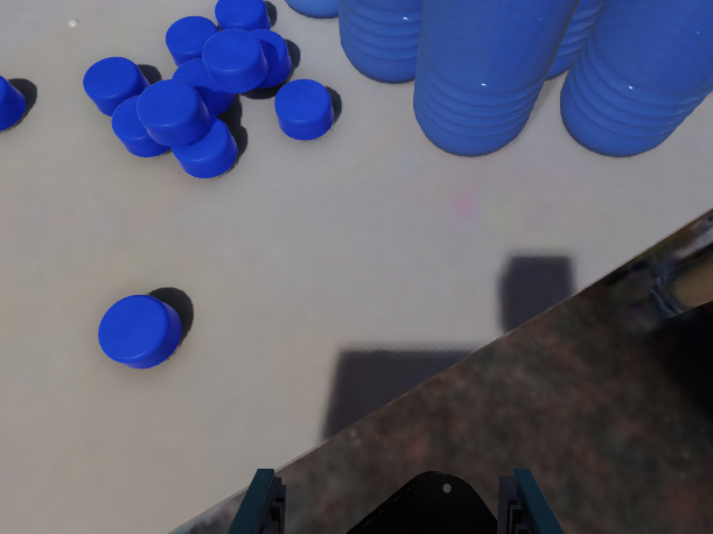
If you measured straight from the spot at x=490, y=522 to the blue bottle cap at pixel x=144, y=338 with a ruler, what would you get? Reply in plain English. Answer: Best guess: 681 millimeters.
how far away is the blue bottle cap at pixel x=144, y=338 from the camera in this shot
Reply in plain English. Answer: About 197 millimeters from the camera.
How far back from the lens is the spot at x=232, y=9? Reply in plain English. Answer: The camera is 261 millimeters from the spot at x=232, y=9.
Report the point-to-point distance between the spot at x=218, y=4 and the spot at x=232, y=9. Reply in plain English. Answer: They're about 9 millimeters apart.
From this vantage point, how far off is the spot at x=296, y=134? Reply in plain English. Answer: It's 241 millimeters away.
